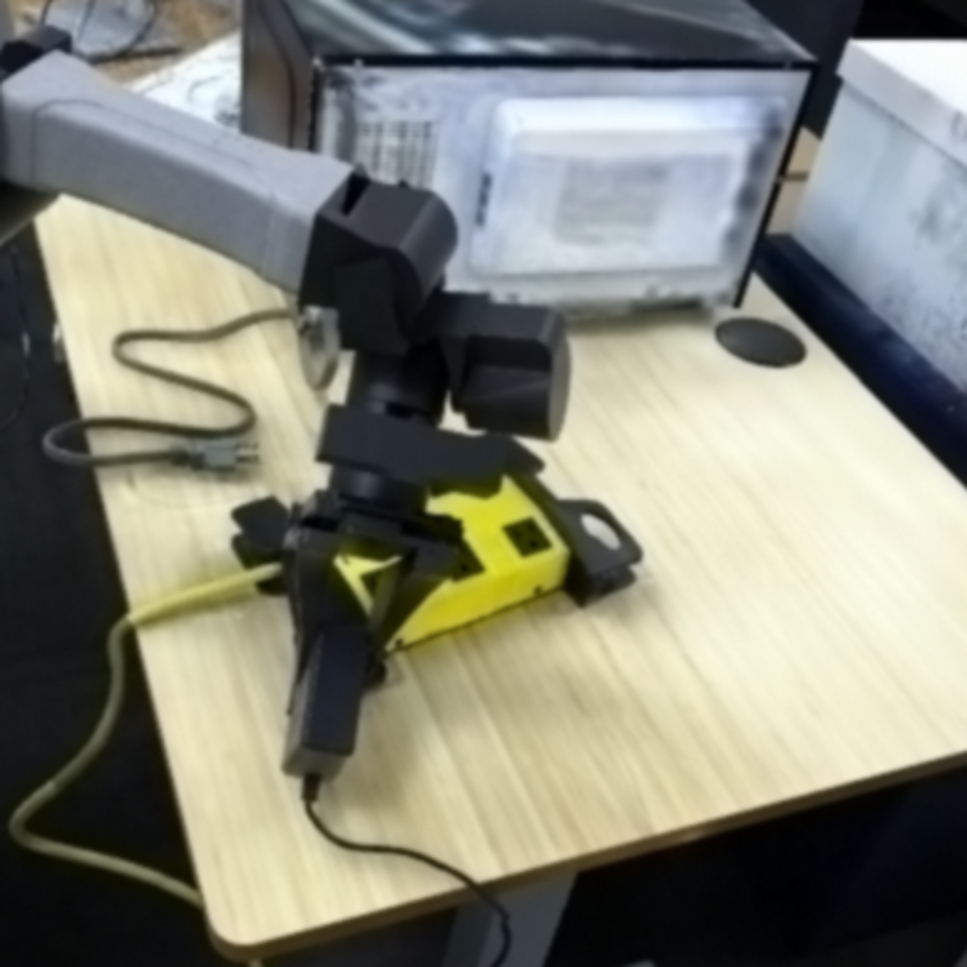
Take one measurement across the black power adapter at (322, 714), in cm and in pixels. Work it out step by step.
Actual span ~ 10.0 cm
Opposite edges: (310, 800), (336, 621)
Span in pixels = sqrt((336 - 310)**2 + (800 - 621)**2) = 181 px
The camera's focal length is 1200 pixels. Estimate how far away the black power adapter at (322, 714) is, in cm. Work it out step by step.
Distance = focal length * actual span / span in pixels = 1200 * 10.0 / 181 = 66.3 cm
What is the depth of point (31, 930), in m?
1.504
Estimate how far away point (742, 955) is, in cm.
160.6
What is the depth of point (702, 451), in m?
1.000
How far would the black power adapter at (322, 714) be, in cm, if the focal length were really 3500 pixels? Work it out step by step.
Distance = focal length * actual span / span in pixels = 3500 * 10.0 / 181 = 193.4 cm
